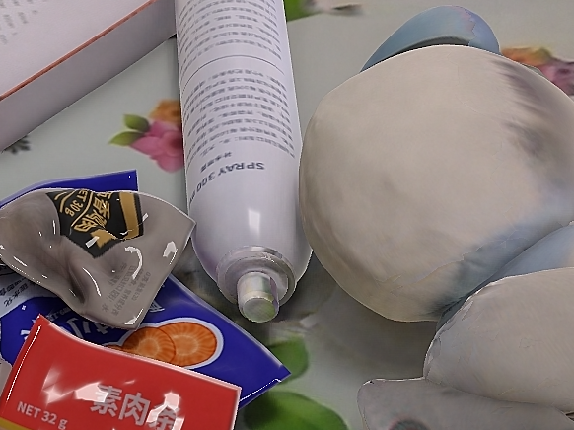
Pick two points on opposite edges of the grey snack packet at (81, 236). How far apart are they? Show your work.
Real size ≈ 7.4 cm
Edge pixels: (12, 201), (165, 280)
Apparent size = √((165 − 12)² + (280 − 201)²) = 172 px
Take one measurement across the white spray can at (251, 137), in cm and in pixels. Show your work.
Real size ≈ 5.1 cm
Edge pixels: (183, 144), (300, 133)
Apparent size = √((300 − 183)² + (144 − 133)²) = 118 px
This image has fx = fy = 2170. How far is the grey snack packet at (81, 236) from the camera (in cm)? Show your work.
Distance = focal length × real size ÷ apparent size = 2170 × 7.4 ÷ 172 = 93.4 cm
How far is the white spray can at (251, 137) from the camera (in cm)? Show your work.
Distance = focal length × real size ÷ apparent size = 2170 × 5.1 ÷ 118 = 93.8 cm
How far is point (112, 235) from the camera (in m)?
0.880
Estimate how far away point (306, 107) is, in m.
1.012
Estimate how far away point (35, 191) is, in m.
0.905
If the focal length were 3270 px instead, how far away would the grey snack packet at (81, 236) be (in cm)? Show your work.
Distance = focal length × real size ÷ apparent size = 3270 × 7.4 ÷ 172 = 140.7 cm
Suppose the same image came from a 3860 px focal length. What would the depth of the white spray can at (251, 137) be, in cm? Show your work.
Distance = focal length × real size ÷ apparent size = 3860 × 5.1 ÷ 118 = 166.8 cm
